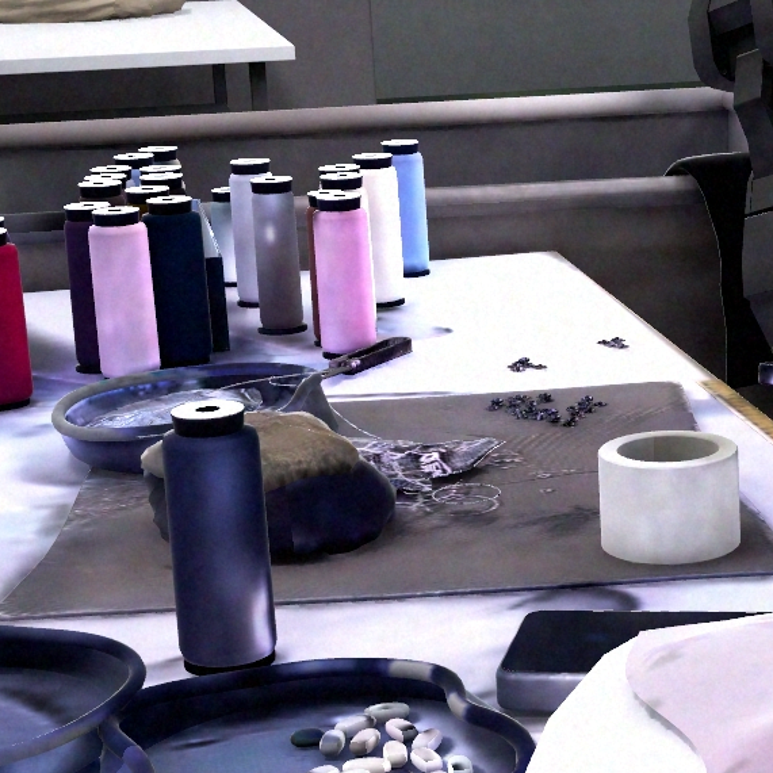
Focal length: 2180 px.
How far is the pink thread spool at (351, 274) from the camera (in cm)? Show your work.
Physical size ≈ 3.5 cm
Edge pixels: (317, 277), (371, 273)
Size in the image = √((371 - 317)² + (277 - 273)²) = 54 px
Distance from the camera = focal length × physical size / size in the image = 2180 × 3.5 / 54 = 141.3 cm
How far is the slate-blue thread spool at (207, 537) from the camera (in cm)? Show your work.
Physical size ≈ 3.8 cm
Edge pixels: (169, 541), (267, 532)
Size in the image = √((267 - 169)² + (541 - 532)²) = 98 px
Distance from the camera = focal length × physical size / size in the image = 2180 × 3.8 / 98 = 84.5 cm
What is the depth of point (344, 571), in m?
0.983
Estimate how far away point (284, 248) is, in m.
1.475
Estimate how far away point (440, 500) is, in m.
1.088
